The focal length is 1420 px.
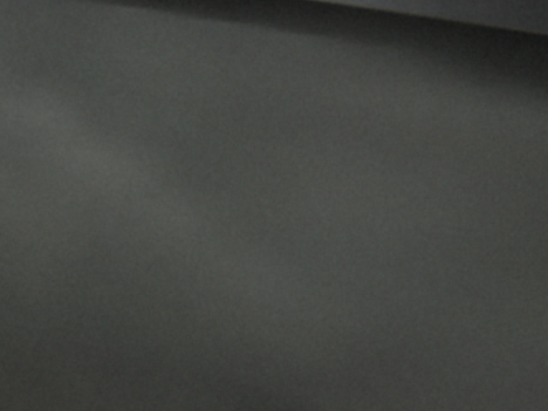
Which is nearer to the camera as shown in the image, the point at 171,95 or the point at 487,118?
the point at 487,118

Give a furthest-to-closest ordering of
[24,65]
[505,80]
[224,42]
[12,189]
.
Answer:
[12,189] → [24,65] → [224,42] → [505,80]

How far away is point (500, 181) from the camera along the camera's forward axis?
82.5 cm

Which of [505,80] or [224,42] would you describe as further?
[224,42]

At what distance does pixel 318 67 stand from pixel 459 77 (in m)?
0.089

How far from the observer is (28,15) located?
0.918 m

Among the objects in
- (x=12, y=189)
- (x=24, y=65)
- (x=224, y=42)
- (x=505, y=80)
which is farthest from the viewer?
(x=12, y=189)

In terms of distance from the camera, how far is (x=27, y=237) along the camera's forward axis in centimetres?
104.8

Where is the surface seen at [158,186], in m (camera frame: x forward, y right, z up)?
(0.956, -0.077, 0.013)

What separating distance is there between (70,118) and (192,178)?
3.68 inches

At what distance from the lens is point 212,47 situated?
86.4cm

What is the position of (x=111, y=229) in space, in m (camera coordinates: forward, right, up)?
(1.001, -0.113, -0.016)

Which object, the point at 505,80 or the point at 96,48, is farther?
the point at 96,48

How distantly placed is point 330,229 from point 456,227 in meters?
0.088

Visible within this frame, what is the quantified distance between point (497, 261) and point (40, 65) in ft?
1.063

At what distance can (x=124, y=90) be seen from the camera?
3.012 ft

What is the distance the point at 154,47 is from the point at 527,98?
0.241 meters

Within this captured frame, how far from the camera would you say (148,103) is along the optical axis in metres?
0.916

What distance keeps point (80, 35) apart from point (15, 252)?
221 mm

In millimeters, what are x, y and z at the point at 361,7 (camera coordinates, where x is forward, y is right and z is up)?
(798, 49, 112)

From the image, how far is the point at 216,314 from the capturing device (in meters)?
1.004

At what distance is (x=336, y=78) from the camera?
835 mm

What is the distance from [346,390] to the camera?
989mm
